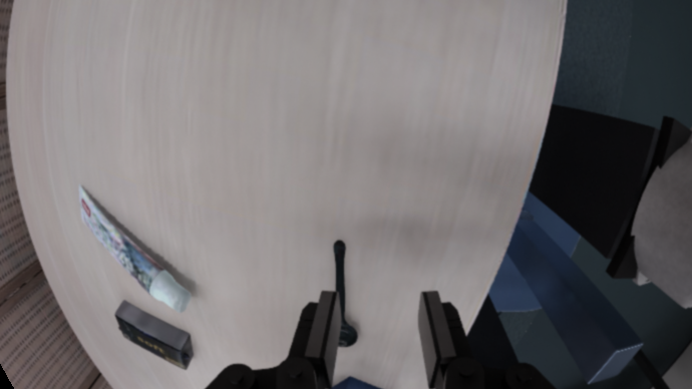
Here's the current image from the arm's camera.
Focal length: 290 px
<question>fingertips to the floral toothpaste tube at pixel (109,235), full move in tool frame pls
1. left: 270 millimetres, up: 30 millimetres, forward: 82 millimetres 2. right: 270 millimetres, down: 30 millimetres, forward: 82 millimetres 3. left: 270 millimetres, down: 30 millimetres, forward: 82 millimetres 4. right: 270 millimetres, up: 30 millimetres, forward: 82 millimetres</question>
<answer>3</answer>
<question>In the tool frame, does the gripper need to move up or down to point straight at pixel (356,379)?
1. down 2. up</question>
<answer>1</answer>
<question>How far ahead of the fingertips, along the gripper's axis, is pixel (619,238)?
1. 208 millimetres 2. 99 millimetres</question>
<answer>2</answer>
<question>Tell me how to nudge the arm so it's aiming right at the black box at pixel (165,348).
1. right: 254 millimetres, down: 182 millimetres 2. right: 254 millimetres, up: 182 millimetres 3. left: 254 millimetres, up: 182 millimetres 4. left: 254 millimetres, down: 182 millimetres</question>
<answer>4</answer>
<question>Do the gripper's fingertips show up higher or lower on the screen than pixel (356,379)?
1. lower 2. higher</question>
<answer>2</answer>
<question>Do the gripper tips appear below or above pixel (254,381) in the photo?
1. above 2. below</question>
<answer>1</answer>
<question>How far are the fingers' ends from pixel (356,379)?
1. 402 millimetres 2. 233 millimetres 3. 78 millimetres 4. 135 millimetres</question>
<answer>2</answer>
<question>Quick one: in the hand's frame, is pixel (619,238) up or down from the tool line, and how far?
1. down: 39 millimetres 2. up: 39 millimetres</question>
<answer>1</answer>
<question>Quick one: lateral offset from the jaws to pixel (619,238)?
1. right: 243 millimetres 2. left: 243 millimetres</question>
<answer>1</answer>
